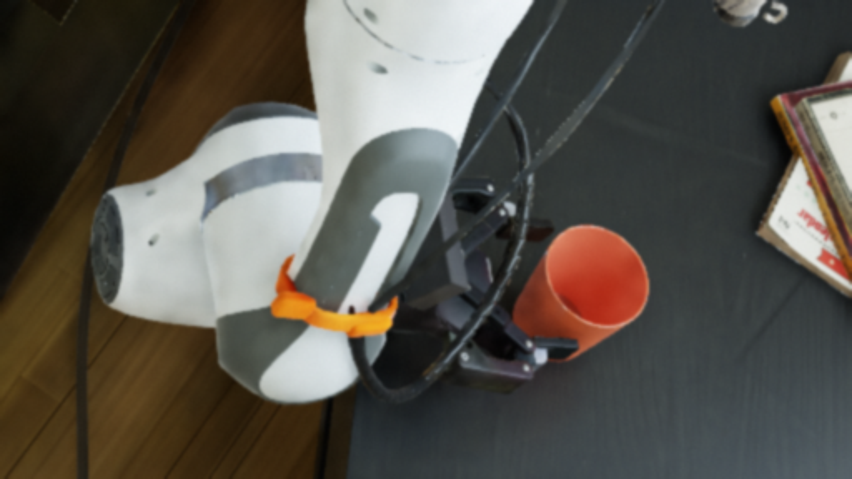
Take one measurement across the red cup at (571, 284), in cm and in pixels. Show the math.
Actual span ≈ 7.4 cm
Edges: (539, 262), (628, 322)
Span in pixels = √((628 − 539)² + (322 − 262)²) = 107 px
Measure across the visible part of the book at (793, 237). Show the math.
Actual span ≈ 4.3 cm
Edges: (774, 246), (825, 225)
Span in pixels = √((825 − 774)² + (246 − 225)²) = 55 px
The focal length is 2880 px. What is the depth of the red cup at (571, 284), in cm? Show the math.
Depth = focal length × actual span ÷ span in pixels = 2880 × 7.4 ÷ 107 = 199.2 cm
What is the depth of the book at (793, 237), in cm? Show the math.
Depth = focal length × actual span ÷ span in pixels = 2880 × 4.3 ÷ 55 = 225.2 cm
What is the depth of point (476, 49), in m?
1.514
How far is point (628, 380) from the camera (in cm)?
201.4
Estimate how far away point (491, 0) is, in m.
1.475
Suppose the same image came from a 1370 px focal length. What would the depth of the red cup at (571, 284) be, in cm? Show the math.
Depth = focal length × actual span ÷ span in pixels = 1370 × 7.4 ÷ 107 = 94.7 cm
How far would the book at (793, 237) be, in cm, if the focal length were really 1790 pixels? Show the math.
Depth = focal length × actual span ÷ span in pixels = 1790 × 4.3 ÷ 55 = 139.9 cm
